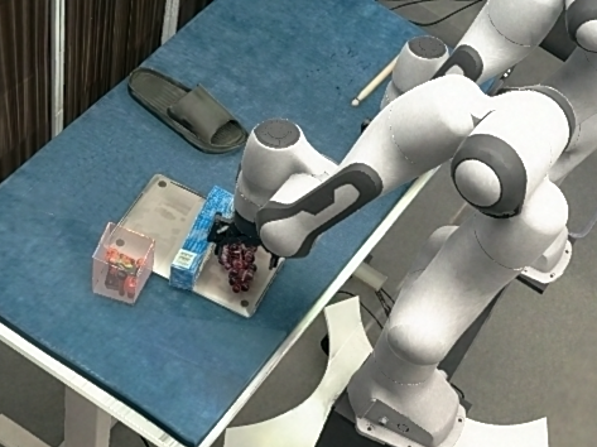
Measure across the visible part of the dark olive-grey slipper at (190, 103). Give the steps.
Actual span ≈ 10.8 cm
Endpoints: (170, 130), (204, 87)
Span in pixels = √((204 − 170)² + (130 − 87)²) = 55 px
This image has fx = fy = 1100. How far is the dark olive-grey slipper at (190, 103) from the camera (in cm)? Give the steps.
Distance from the camera = focal length × actual span ÷ span in pixels = 1100 × 10.8 ÷ 55 = 216.0 cm
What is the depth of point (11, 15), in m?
2.12
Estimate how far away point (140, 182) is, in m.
2.11
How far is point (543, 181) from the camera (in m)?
1.48
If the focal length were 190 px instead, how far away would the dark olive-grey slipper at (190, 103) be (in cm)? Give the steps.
Distance from the camera = focal length × actual span ÷ span in pixels = 190 × 10.8 ÷ 55 = 37.3 cm
